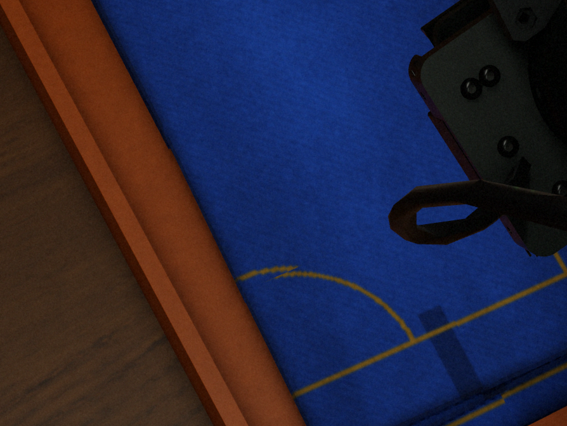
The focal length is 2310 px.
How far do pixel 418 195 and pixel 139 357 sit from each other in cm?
52.0

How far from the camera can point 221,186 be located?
98.2cm

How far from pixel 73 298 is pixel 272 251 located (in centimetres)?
8.9

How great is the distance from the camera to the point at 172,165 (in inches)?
39.66

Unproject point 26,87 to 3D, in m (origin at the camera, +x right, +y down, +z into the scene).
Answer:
(-0.115, -0.056, 1.033)

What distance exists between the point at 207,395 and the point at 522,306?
0.447ft

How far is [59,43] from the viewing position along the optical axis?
3.403 feet

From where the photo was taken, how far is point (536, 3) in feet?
1.982

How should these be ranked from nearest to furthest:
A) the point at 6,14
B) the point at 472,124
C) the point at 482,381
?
the point at 472,124 < the point at 482,381 < the point at 6,14

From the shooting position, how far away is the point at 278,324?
0.953m

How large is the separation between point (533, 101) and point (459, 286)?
13.49 inches

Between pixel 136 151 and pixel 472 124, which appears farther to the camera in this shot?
pixel 136 151

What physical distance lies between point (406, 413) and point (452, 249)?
76 mm

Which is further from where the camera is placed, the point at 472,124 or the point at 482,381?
the point at 482,381

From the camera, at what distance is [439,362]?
3.090ft

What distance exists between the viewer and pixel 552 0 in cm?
60.5

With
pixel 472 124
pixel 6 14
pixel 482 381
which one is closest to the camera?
pixel 472 124

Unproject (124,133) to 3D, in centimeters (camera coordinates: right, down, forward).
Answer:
(-7.0, -3.5, 101.6)

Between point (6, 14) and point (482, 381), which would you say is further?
point (6, 14)

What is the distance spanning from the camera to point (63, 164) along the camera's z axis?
39.97 inches

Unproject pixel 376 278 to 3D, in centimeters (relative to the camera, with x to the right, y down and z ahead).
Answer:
(3.9, 2.7, 96.0)

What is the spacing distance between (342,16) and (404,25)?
0.092 feet

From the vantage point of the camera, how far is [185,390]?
965mm
